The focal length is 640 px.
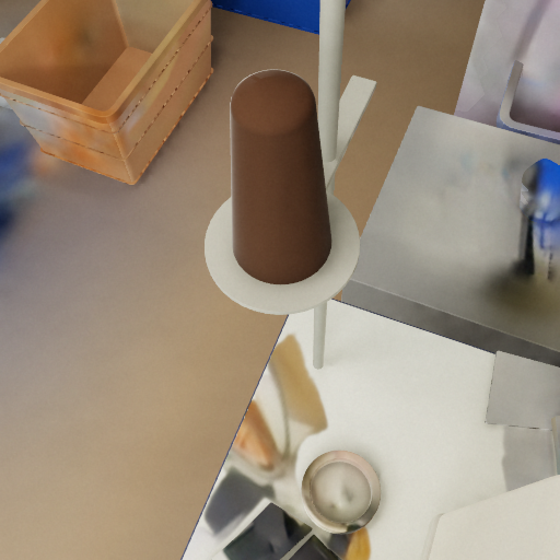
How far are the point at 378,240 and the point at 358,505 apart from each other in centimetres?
49.5

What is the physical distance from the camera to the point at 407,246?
42.27 inches

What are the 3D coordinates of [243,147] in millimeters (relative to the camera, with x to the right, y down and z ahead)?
(-18, -64, 304)

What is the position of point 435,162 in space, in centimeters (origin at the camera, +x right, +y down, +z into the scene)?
(28.4, -21.4, 115.7)

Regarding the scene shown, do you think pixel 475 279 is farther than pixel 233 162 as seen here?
Yes

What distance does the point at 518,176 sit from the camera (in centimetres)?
113.5

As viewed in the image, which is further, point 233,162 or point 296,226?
point 296,226

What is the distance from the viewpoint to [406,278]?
1.045m

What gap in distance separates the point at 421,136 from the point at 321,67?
2.833 ft

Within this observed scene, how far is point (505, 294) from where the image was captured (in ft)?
3.357

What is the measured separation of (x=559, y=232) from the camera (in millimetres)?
1076

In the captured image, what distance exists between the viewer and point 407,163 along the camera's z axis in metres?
1.158

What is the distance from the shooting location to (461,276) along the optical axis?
104.3cm

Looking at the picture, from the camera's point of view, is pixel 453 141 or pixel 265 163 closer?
pixel 265 163

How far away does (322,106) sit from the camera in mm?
397

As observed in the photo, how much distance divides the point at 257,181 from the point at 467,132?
96.9 centimetres

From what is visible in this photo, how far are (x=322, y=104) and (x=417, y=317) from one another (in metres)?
0.720
